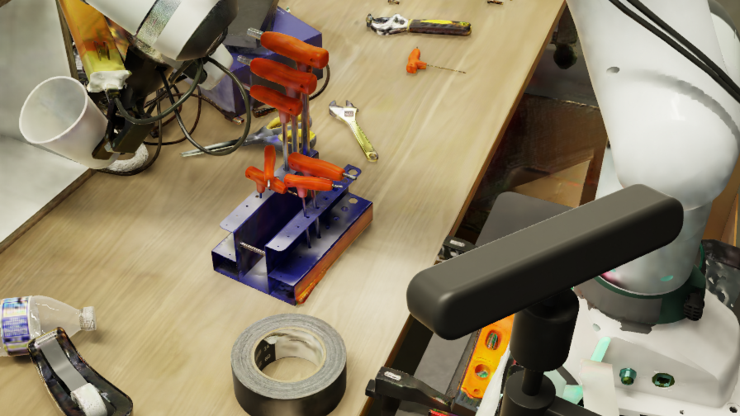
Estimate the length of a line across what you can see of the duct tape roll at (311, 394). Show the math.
True span ~ 12.5 cm
Opposite edges: (232, 369), (346, 369)
Apparent span = 346 - 232 = 114 px
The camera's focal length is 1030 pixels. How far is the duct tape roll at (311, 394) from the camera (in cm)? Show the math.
Distance from the camera = focal length * true span / apparent span = 1030 * 12.5 / 114 = 112.9 cm
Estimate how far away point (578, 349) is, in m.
1.084
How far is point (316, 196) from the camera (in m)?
1.298
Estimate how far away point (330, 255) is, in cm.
130.8
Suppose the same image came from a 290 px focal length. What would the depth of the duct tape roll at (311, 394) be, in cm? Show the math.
Distance from the camera = focal length * true span / apparent span = 290 * 12.5 / 114 = 31.8 cm
